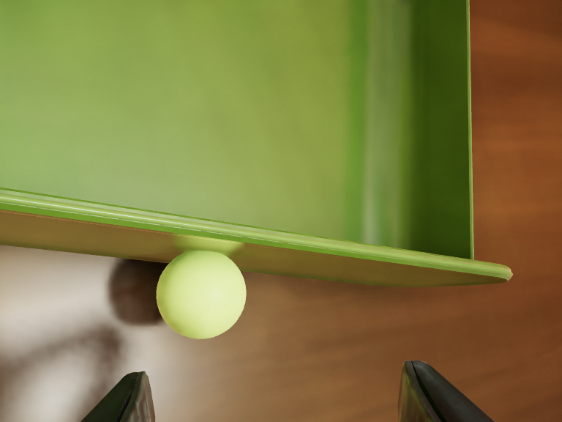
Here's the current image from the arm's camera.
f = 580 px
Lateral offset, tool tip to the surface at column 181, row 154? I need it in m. left by 0.027 metres
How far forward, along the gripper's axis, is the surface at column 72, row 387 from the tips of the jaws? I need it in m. around 0.057 metres
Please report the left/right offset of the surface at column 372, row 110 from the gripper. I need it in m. right by 0.047 metres
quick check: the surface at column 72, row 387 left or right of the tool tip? left
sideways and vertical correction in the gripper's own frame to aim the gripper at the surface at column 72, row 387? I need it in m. left by 0.056 metres and down by 0.051 metres
